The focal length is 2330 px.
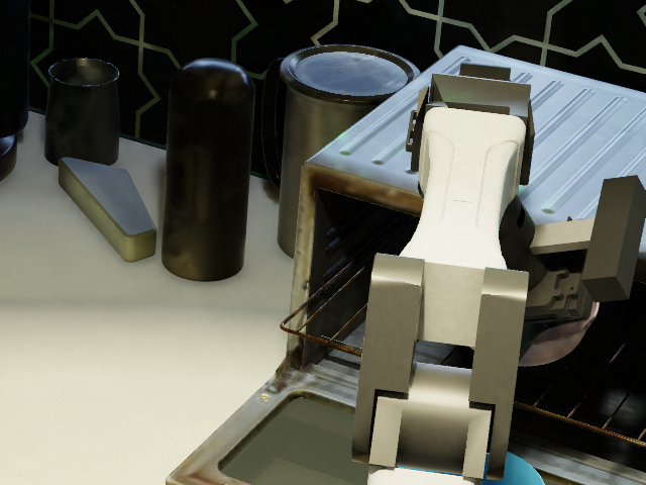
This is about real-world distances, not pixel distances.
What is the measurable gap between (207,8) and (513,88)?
829 millimetres

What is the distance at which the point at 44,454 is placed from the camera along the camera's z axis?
6.141ft

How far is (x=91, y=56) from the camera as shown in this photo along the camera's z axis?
2.397 m

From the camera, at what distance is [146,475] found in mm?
1855

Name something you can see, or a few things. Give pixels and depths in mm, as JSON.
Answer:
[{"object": "dark cylindrical container", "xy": [221, 130], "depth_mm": 2079}, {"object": "dark metallic container", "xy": [89, 114], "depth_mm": 2315}, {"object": "small tapered block", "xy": [124, 226], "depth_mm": 2176}, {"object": "metal coffee container", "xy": [359, 72], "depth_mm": 2162}]

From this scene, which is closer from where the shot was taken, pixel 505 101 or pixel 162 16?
pixel 505 101

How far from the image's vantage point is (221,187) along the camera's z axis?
2106 millimetres

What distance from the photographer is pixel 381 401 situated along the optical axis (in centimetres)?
134.2

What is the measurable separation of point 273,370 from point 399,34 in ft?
1.272

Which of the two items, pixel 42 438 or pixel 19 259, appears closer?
pixel 42 438

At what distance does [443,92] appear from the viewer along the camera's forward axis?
1515 mm

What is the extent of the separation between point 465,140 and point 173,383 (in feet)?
1.953

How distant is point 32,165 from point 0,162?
0.202 feet

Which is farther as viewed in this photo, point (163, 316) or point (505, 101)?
point (163, 316)

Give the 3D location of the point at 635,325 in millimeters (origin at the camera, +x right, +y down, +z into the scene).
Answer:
(263, 70, 1959)

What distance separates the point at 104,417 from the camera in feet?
6.324

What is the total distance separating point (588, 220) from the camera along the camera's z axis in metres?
1.598

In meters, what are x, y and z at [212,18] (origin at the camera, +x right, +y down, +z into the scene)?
(-0.110, -0.222, 2.311)
